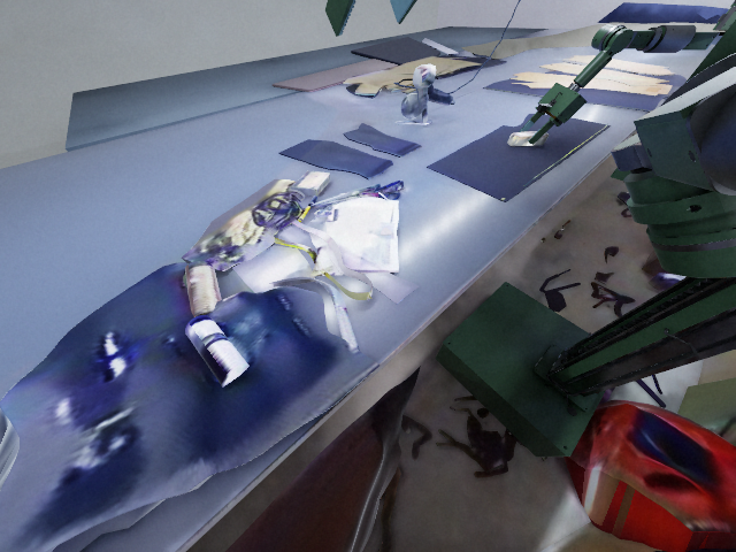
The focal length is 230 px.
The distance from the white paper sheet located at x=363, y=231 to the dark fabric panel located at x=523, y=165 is 65 centimeters.
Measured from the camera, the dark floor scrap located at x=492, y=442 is 96 centimeters away.
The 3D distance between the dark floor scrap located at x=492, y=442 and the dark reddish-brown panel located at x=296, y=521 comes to 86 centimeters.
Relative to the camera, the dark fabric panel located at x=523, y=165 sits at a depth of 80 centimeters.
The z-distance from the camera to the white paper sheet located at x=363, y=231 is 61 centimeters.
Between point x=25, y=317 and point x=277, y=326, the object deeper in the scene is point x=25, y=317.
